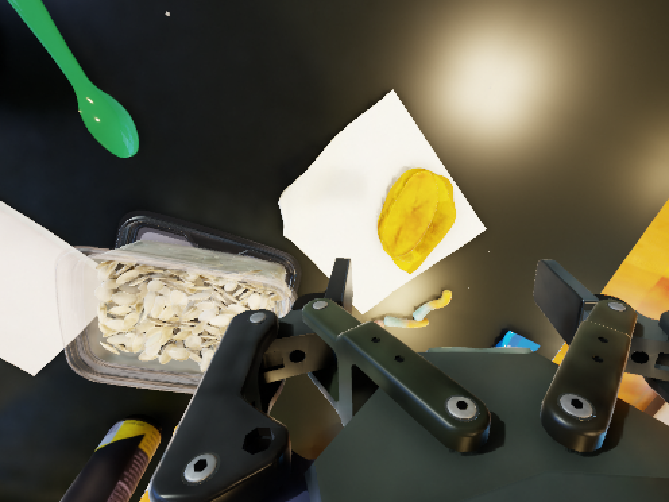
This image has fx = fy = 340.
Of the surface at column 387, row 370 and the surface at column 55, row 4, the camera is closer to the surface at column 387, row 370.
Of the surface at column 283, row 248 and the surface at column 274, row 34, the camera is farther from the surface at column 283, row 248.
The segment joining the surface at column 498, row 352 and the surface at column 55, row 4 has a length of 37 centimeters.
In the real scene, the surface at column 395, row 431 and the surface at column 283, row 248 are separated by 30 centimeters, point to point.
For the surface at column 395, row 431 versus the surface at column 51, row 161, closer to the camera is the surface at column 395, row 431.
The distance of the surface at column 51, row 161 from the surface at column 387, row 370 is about 37 centimeters.
